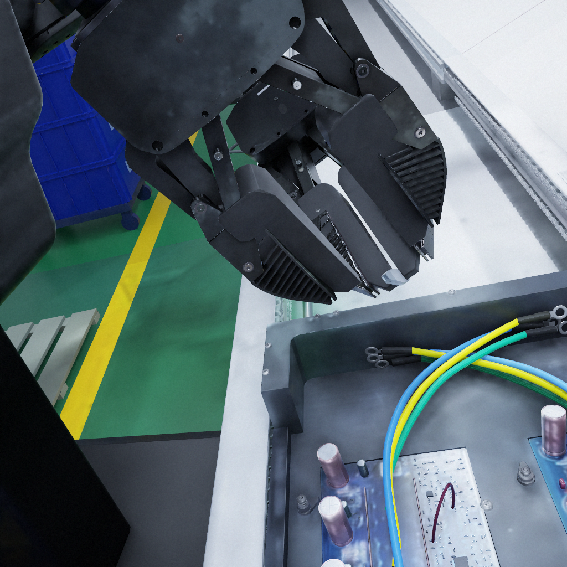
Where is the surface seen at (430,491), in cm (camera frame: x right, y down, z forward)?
(9.0, 12.7, 36.0)

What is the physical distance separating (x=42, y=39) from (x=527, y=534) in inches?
26.20

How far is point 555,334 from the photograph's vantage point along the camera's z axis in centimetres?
44.3

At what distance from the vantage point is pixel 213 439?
3.658 feet

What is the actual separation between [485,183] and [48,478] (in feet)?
2.511

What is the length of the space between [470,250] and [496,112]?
211 mm

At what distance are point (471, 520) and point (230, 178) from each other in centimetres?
24.0

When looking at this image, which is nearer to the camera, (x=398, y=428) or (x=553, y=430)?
(x=553, y=430)

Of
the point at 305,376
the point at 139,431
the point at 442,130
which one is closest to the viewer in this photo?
the point at 305,376

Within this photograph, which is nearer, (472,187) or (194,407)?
(472,187)

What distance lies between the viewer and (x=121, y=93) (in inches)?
8.24

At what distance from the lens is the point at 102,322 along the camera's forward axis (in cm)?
210.2

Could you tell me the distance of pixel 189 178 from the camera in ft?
0.829

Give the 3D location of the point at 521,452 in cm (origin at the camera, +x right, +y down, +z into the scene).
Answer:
(14.9, 10.6, 37.0)

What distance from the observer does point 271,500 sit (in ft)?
1.232

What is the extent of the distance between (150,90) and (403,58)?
5.029 ft

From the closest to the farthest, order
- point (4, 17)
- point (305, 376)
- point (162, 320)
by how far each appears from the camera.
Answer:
point (305, 376) → point (4, 17) → point (162, 320)

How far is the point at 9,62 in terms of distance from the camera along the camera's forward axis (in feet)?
1.806

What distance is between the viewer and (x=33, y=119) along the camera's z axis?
595 millimetres

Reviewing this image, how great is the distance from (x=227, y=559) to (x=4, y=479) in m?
0.497

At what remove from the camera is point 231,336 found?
183.7cm

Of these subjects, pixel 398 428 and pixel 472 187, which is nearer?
pixel 398 428

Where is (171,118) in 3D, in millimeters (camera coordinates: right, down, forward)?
(-41, -61, 217)
